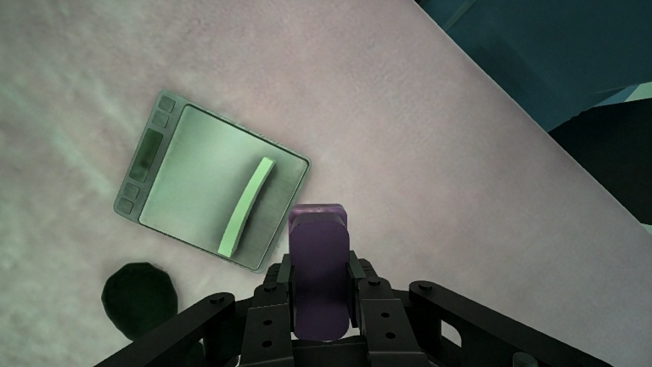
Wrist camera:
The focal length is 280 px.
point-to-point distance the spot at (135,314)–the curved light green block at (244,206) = 0.11 metres
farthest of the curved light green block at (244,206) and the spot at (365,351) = the curved light green block at (244,206)
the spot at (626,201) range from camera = 0.44 metres
